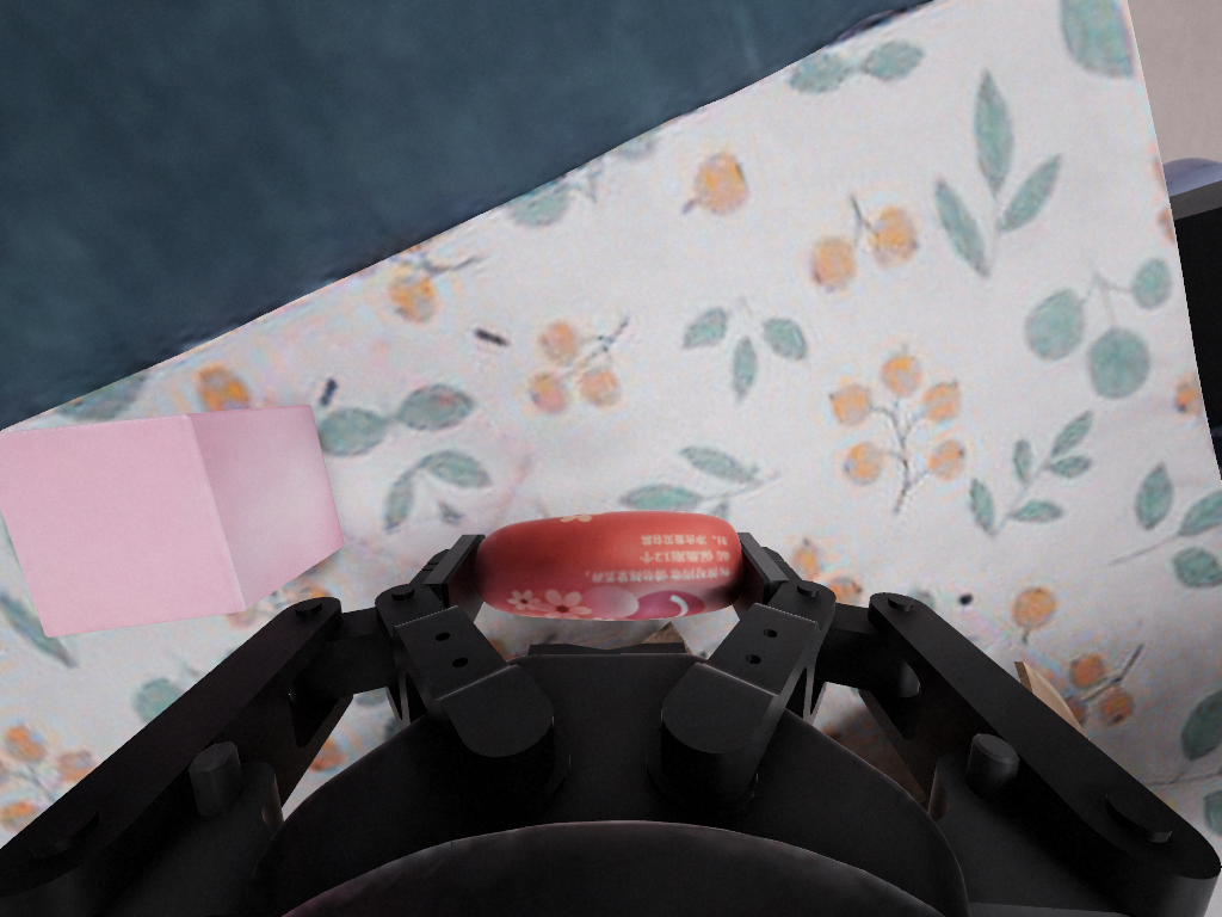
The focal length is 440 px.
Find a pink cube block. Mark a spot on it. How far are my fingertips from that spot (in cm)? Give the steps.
Where the fingertips would meet: pixel (606, 555), depth ≈ 15.4 cm
Pink cube block: pixel (91, 548), depth ≈ 14.5 cm
Forward = object depth - fingertip depth = 14.5 - 15.4 = -0.9 cm
Right of the fingertips ≈ -17.1 cm
Down from the fingertips ≈ -0.4 cm
Total distance = √(forward² + right² + down²) = √((-0.9)² + (-17.1)² + (-0.4)²) = 17.1 cm
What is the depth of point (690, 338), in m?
0.200
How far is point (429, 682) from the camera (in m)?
0.067
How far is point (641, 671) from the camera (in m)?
0.078
